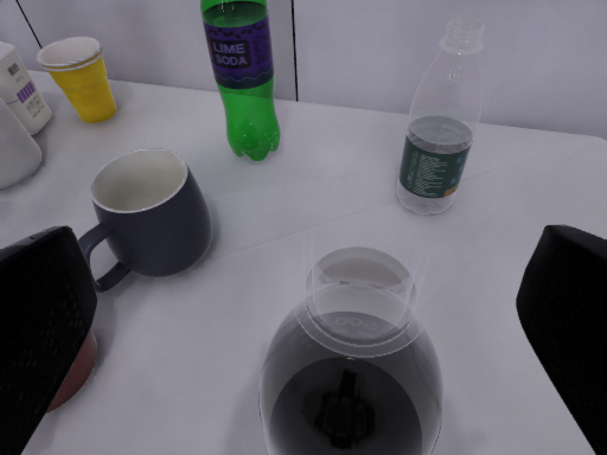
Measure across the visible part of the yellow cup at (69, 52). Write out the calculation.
Real span: about 7.3 cm
Edges: (37, 59), (100, 46)
Span in pixels = sqrt((100 - 37)^2 + (59 - 46)^2) = 64 px
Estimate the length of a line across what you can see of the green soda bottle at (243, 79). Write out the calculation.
Real span: about 5.9 cm
Edges: (215, 82), (274, 76)
Span in pixels = sqrt((274 - 215)^2 + (82 - 76)^2) = 59 px
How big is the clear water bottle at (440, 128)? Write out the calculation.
Real span: about 17.2 cm
Edges: (417, 213), (471, 18)
Span in pixels = sqrt((471 - 417)^2 + (213 - 18)^2) = 202 px
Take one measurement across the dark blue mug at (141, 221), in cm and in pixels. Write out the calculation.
Real span: about 11.1 cm
Edges: (119, 156), (161, 277)
Span in pixels = sqrt((161 - 119)^2 + (277 - 156)^2) = 128 px
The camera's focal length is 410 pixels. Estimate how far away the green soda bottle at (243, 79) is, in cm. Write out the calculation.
Depth = focal length * real span / span in pixels = 410 * 5.9 / 59 = 41.0 cm
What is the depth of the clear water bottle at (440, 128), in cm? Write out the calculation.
Depth = focal length * real span / span in pixels = 410 * 17.2 / 202 = 34.9 cm
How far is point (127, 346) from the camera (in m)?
0.333
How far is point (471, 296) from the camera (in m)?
0.350
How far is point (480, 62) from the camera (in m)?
0.469
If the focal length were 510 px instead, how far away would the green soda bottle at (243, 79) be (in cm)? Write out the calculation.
Depth = focal length * real span / span in pixels = 510 * 5.9 / 59 = 51.0 cm
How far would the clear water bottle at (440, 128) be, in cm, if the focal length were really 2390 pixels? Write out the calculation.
Depth = focal length * real span / span in pixels = 2390 * 17.2 / 202 = 203.5 cm
